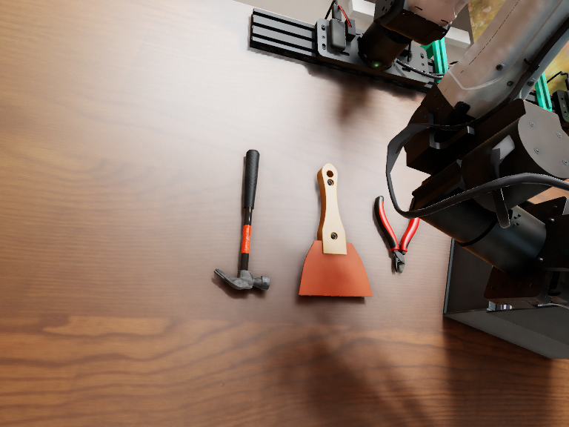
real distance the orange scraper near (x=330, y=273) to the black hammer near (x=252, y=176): 15.8 centimetres
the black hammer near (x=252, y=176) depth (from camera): 55.2 centimetres
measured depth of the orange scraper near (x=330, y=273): 55.0 centimetres
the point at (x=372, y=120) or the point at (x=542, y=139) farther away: the point at (x=372, y=120)
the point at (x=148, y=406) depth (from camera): 44.4 centimetres
